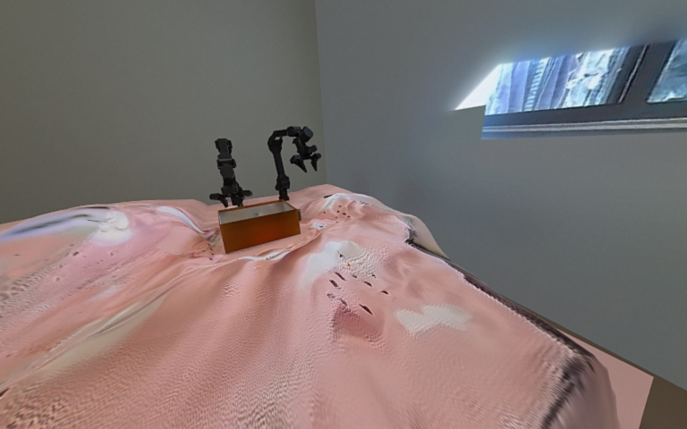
1. Tell me how far into the scene the pink duvet at pixel (385, 232) sits, measured from the camera.
[A] 80.4cm
[B] 37.7cm
[C] 364.9cm
[D] 171.2cm
[A] 80.4cm
2. Distance of the surface at (208, 260) from the lens?
[A] 144.0cm
[B] 70.8cm
[B] 70.8cm
3. I want to know how far the orange open box at pixel (279, 225) is from the camera.
[A] 83.9cm
[B] 142.0cm
[A] 83.9cm
4. Which is nearer to the camera, would you say: the surface at (103, 276) or the surface at (207, 248)?
[A] the surface at (207, 248)
[B] the surface at (103, 276)
[B] the surface at (103, 276)
5. Report the point-to-point distance between the pink duvet at pixel (385, 232) and the orange open box at pixel (279, 225).
[A] 69.1cm
[B] 43.0cm
[B] 43.0cm
6. How far from the camera would you say the surface at (272, 227) is?
[A] 38.8cm
[B] 82.5cm
[B] 82.5cm
7. How far is the surface at (257, 289) from me, looking through this camera?
[A] 109.4cm
[B] 51.2cm
[C] 74.8cm
[D] 35.0cm
[B] 51.2cm
8. Could you estimate how far the surface at (49, 215) is from the camera?
[A] 62.5cm
[B] 29.9cm
[C] 130.4cm
[D] 14.3cm
[A] 62.5cm
